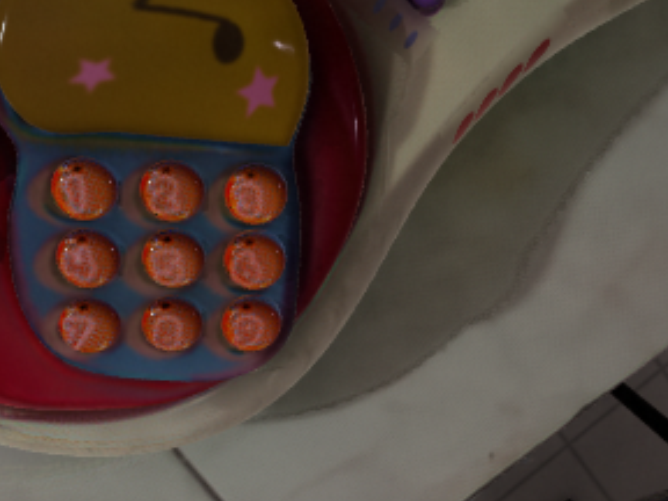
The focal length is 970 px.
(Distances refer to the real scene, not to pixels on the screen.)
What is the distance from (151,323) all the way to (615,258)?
7.73 inches

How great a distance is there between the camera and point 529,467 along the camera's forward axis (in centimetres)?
162.0

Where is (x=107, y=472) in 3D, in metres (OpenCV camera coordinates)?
(-0.083, 0.082, 0.357)

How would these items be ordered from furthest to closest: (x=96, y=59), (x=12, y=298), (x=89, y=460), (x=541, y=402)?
(x=541, y=402) → (x=89, y=460) → (x=12, y=298) → (x=96, y=59)

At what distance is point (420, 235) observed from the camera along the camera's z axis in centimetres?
36.3

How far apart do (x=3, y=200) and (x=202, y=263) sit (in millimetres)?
53

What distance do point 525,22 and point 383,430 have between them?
0.166 m

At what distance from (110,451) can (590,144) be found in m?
0.208

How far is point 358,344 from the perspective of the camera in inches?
14.36

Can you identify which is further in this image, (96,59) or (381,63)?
(381,63)

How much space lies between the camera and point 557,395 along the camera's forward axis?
380mm

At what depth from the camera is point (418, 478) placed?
0.376 metres

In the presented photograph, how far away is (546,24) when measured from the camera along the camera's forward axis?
28.3cm

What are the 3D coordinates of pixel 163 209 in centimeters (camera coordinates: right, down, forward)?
(-4.4, -1.0, 25.1)

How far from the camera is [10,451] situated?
0.351 metres

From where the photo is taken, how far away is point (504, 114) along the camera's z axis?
362mm

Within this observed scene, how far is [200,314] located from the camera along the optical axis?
0.266m

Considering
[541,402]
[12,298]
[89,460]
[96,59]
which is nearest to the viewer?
[96,59]

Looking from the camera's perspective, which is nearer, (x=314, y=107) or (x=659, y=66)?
(x=314, y=107)

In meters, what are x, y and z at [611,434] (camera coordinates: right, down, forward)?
(0.477, 0.317, 1.635)

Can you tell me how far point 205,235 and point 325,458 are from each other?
0.141 m

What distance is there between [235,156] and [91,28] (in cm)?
4.7

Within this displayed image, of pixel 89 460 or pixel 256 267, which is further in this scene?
pixel 89 460
